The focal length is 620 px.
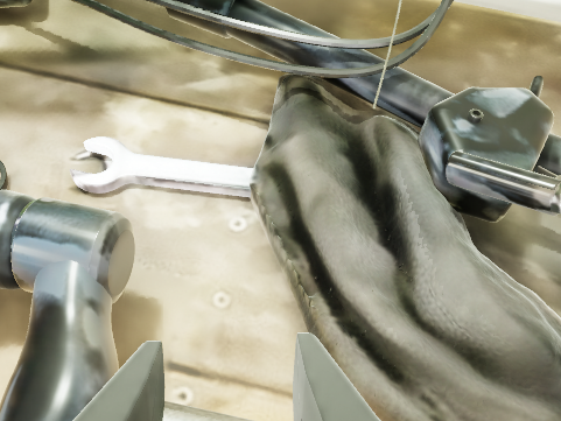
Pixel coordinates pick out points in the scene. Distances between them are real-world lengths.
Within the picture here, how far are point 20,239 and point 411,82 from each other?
193 millimetres

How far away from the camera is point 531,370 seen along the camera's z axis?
232 mm

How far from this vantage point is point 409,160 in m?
0.284

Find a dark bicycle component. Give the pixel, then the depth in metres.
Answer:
(492,169), 0.254 metres

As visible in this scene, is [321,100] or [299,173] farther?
[321,100]

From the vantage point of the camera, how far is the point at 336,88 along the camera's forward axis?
1.079ft

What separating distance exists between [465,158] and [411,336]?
0.257ft

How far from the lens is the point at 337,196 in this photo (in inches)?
10.81

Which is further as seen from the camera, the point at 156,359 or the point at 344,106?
the point at 344,106

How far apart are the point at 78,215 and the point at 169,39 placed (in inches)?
5.03

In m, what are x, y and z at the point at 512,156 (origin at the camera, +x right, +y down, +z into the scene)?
(0.099, -0.023, 0.267)

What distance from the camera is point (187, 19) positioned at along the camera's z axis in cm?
32.8

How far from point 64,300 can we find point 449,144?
0.170 m

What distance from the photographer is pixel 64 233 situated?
0.213 m

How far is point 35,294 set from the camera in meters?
0.212

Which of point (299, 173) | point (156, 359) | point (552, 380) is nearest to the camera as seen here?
point (156, 359)

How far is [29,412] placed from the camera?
186mm

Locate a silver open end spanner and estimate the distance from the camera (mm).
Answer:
(138, 167), 301 mm

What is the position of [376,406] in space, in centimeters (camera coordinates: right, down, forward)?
(3.5, 7.2, 23.3)
